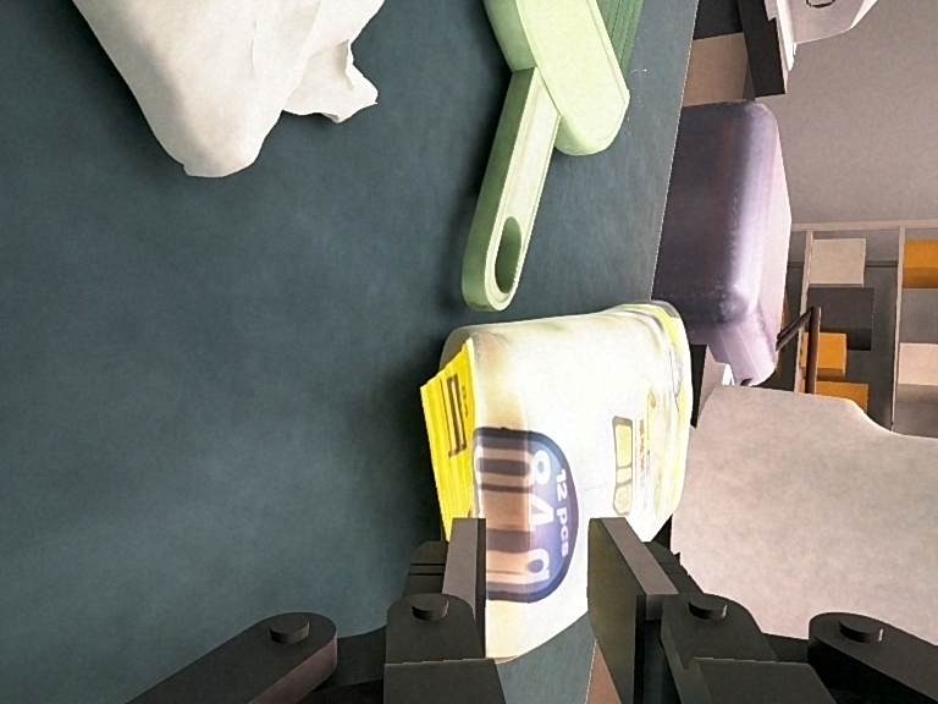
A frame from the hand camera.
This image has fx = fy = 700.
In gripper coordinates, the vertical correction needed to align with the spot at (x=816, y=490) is 5.4 cm down.
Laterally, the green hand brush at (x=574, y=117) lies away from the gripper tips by 2.3 cm to the right.
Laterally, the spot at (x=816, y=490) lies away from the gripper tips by 16.6 cm to the right.
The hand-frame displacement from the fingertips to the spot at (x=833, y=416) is 19.4 cm to the right, 2.3 cm down and 26.3 cm forward.
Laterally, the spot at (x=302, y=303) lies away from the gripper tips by 5.1 cm to the left.
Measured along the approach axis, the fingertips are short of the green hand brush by 12.2 cm.
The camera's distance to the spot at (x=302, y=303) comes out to 15.5 cm.
